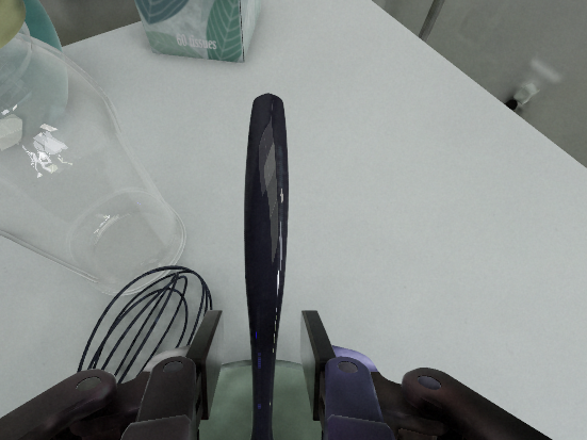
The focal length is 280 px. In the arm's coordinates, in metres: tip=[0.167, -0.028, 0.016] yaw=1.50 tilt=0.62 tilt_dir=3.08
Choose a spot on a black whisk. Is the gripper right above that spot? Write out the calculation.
Black whisk: at (106, 363)
Going straight down, the gripper lands at: (262, 332)
Offset right in the image ≈ -0.089 m
Offset up in the image ≈ -0.012 m
Image right, in the arm's axes = (cos(yaw), sin(yaw)) = (cos(1.50), sin(1.50)) = (0.071, 0.997)
Image up, in the arm's axes = (-sin(yaw), cos(yaw)) = (-0.997, 0.071)
Move = offset right × image right + offset up × image up = -0.089 × (0.071, 0.997) + (-0.012) × (-0.997, 0.071) = (0.006, -0.090) m
New position = tip + move = (0.167, -0.028) + (0.006, -0.090) = (0.173, -0.118) m
Distance to move = √(0.006² + (-0.090)²) = 0.090 m
Lined up (within 0.02 m)? 0.090 ≥ 0.02, so no
